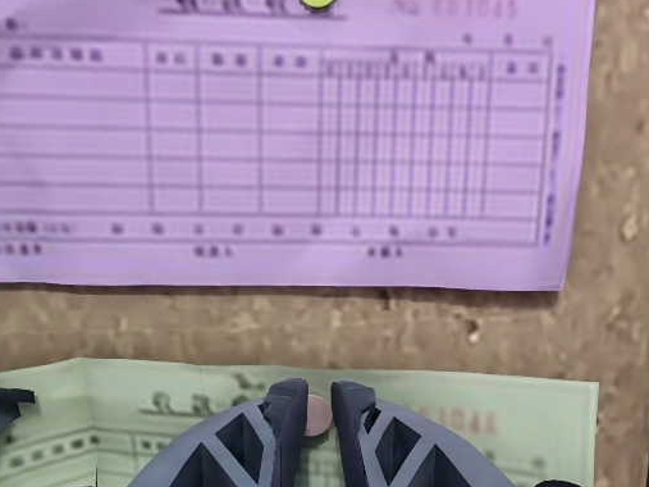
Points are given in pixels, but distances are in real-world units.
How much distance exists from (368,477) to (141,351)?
0.094 m

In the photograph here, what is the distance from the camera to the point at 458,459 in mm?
71

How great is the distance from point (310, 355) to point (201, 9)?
3.83 inches

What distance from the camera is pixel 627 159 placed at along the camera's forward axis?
13.8 centimetres

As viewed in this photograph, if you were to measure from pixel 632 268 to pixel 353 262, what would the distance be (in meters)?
0.083

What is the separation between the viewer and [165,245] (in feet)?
0.440

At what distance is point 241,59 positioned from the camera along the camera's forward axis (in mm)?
130

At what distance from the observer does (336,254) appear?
0.136 meters

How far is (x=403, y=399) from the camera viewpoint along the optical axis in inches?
4.51

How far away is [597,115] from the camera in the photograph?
0.445 feet

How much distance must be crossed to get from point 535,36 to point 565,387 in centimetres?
9.0

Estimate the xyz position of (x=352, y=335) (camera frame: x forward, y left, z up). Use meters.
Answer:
(0.142, -0.008, -0.027)

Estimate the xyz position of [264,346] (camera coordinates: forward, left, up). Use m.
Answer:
(0.141, 0.017, -0.030)

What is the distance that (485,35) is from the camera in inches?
5.13
